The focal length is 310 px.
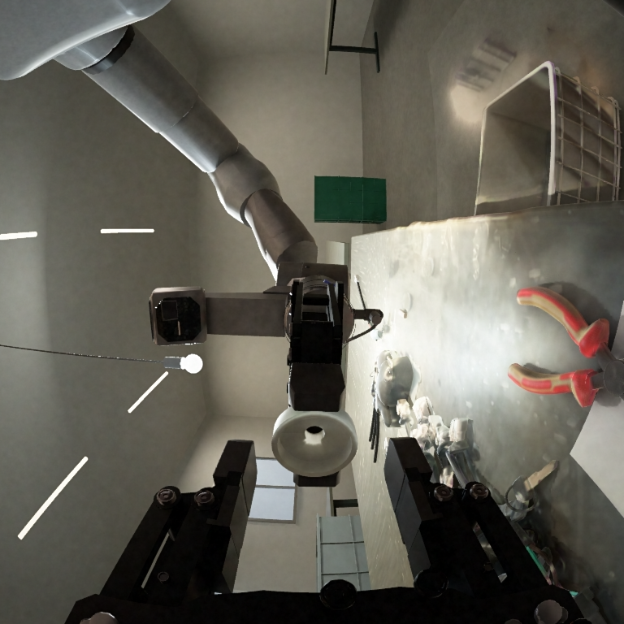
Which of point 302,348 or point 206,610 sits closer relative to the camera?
point 206,610

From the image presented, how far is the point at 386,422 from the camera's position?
1.621 ft

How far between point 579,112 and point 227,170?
89.2cm

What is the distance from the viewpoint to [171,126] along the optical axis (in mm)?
348

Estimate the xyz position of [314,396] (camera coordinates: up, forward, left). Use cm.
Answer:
(-2.6, 9.1, -0.1)

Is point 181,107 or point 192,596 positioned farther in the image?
point 181,107

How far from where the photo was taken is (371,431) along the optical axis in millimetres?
759

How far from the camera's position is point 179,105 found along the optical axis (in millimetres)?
326

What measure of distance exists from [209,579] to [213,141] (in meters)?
0.505

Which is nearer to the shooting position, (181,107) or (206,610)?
(206,610)

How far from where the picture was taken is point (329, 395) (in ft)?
0.298

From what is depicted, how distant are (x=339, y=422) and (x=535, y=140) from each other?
4.239 ft

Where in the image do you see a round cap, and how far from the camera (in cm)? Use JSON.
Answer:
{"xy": [331, 445], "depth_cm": 10.3}

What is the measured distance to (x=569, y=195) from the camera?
544 mm

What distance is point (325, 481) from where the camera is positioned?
0.100 meters

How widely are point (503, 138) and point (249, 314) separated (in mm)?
1118

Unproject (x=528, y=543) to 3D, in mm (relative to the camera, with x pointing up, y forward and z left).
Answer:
(-151, 122, -141)

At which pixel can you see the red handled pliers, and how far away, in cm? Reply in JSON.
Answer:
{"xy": [582, 389], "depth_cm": 11.7}

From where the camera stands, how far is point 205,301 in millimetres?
243
